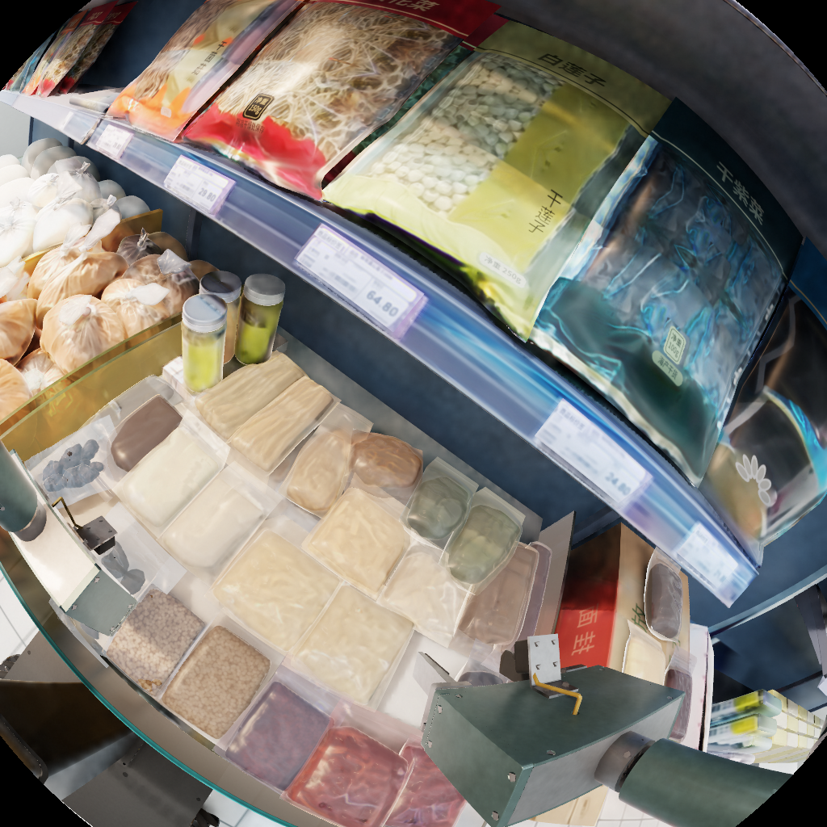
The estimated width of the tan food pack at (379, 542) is 10.9 centimetres.
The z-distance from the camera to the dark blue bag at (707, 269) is 19.5 centimetres.
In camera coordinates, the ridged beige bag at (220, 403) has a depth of 45.2 centimetres.
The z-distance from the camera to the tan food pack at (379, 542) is 42.9 centimetres.
